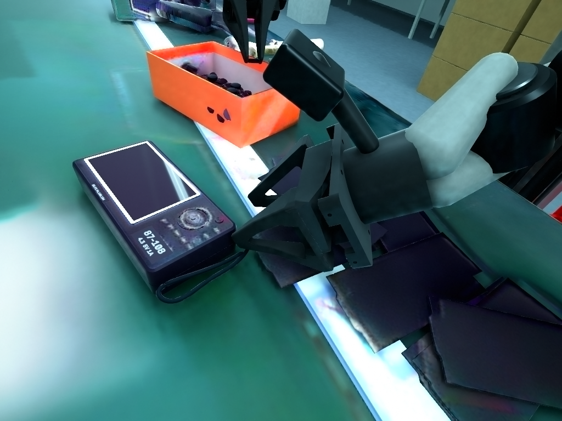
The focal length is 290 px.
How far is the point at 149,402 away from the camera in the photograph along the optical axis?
0.577 feet

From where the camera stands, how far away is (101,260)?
0.787ft

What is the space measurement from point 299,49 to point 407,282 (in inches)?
7.68

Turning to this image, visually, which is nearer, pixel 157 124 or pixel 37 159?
pixel 37 159

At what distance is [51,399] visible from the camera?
0.171m

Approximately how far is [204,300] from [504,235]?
1.030 ft

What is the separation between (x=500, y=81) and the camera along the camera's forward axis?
16.8cm

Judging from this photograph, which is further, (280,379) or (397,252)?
(397,252)

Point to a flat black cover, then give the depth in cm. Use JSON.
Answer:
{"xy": [512, 358], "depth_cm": 20.8}

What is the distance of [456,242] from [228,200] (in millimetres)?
238

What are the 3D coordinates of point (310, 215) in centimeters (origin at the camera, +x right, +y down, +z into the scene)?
(1.8, 0.3, 17.9)

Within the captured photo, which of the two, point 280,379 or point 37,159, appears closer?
point 280,379

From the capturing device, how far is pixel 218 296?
0.754 ft

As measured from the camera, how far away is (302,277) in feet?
0.794

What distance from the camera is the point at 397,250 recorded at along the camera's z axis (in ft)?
0.874

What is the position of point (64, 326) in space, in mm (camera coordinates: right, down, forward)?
(-147, 79, 200)

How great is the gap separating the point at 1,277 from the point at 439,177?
0.317 meters

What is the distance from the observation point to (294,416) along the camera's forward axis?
180mm
